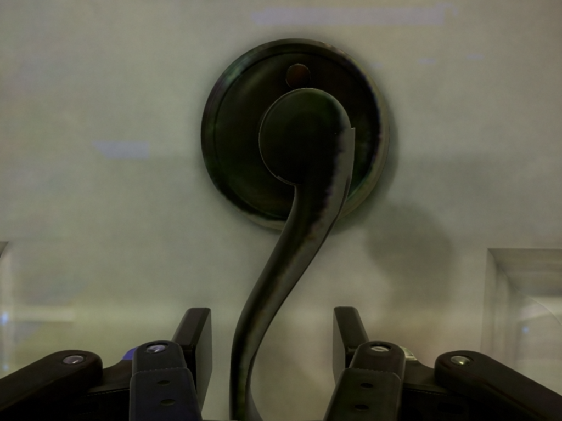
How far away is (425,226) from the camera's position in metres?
0.204

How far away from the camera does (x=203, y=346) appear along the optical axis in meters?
0.161

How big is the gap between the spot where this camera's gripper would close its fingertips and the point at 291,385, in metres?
0.037

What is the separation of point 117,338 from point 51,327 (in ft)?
0.080

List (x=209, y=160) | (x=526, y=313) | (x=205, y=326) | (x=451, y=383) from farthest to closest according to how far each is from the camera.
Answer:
(x=526, y=313) > (x=209, y=160) > (x=205, y=326) > (x=451, y=383)

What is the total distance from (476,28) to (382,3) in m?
0.034

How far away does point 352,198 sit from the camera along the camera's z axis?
0.646 ft

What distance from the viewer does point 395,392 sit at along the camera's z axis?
0.348 feet

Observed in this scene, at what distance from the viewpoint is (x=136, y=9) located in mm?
196

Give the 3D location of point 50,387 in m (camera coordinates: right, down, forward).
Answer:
(-0.049, 0.037, 0.120)

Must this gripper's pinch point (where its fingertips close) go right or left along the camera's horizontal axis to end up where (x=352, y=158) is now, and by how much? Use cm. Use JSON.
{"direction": "right", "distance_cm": 2.2}

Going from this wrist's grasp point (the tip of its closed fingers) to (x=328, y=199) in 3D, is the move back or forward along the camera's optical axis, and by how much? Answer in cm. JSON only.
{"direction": "back", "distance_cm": 3.5}

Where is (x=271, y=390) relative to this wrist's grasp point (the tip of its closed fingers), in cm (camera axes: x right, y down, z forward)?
(-0.1, 2.6, 2.7)

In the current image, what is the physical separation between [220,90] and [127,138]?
38 mm

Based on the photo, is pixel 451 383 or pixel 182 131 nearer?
pixel 451 383

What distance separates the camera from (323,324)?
20.9cm

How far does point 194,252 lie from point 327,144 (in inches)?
3.07

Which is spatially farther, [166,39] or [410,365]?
[166,39]

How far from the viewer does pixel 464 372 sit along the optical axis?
124 millimetres

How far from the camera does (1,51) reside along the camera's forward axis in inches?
7.77

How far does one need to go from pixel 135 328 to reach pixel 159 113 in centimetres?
7.8

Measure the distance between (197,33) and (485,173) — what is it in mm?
113

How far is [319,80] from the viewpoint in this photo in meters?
0.193

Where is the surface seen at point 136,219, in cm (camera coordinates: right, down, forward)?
(-5.2, 0.3, 20.4)

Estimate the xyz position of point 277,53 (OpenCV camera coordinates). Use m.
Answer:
(-0.001, -0.053, 0.192)

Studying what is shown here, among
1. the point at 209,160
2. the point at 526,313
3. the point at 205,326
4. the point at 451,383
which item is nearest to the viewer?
the point at 451,383
